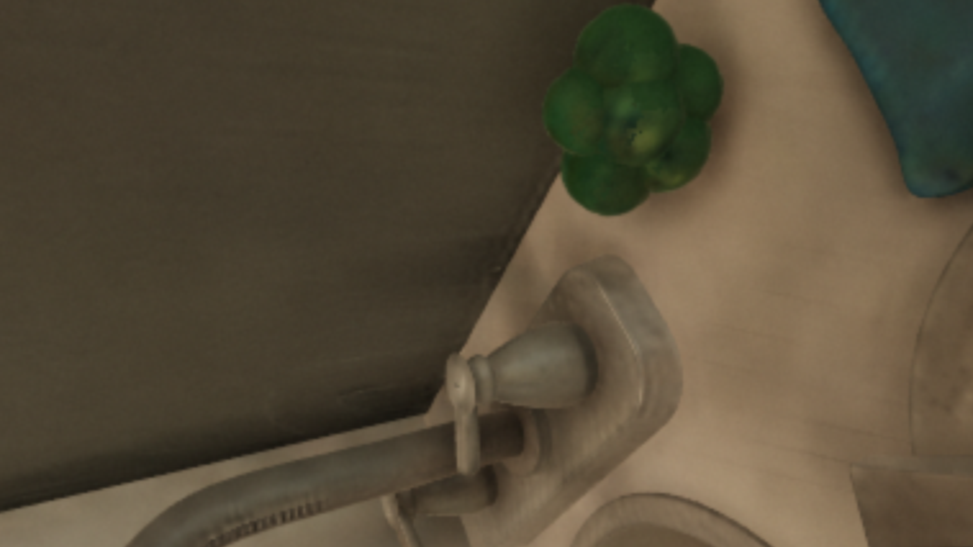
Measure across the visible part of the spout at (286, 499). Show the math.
True span ≈ 1.8 cm
Edge pixels: (274, 465), (293, 520)
Apparent span = √((293 - 274)² + (520 - 465)²) = 58 px
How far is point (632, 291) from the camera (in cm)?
20.5
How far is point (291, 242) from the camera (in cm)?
21.5
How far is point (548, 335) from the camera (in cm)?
20.6
